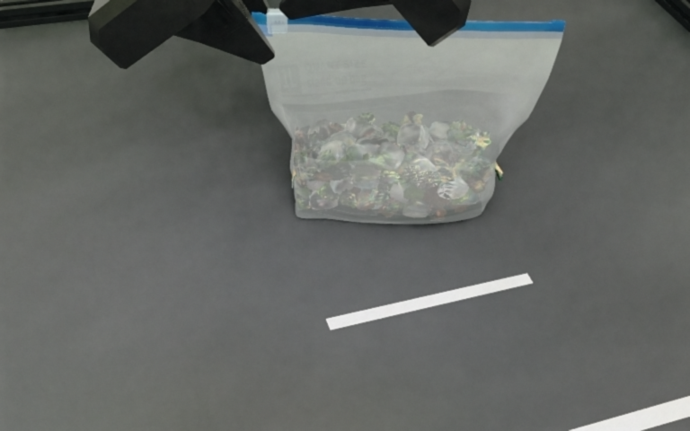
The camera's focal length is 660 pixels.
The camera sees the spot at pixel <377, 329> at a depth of 43.9 centimetres.
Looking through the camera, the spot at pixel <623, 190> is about 53.5 centimetres away.
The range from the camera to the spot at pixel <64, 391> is 40.2 centimetres.
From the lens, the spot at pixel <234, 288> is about 45.7 centimetres away.
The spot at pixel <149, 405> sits 39.8 centimetres from the camera.
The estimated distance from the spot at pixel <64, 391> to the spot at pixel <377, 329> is 19.8 centimetres.
